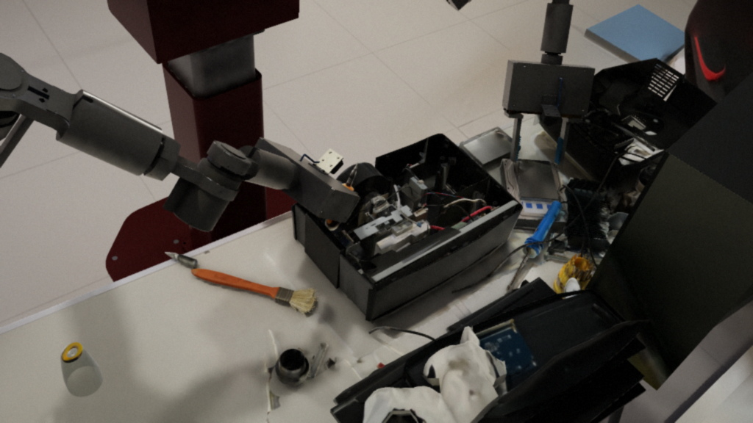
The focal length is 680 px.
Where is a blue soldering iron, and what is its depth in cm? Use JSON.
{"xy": [538, 233], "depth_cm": 115.5}
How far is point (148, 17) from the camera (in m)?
0.99
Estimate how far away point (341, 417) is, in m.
0.85
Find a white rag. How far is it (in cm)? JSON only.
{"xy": [472, 369], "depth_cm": 85.1}
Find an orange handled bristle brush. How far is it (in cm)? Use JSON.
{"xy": [279, 294], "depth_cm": 104.8}
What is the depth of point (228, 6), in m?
1.06
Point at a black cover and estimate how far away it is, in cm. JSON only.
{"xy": [569, 355], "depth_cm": 89.8}
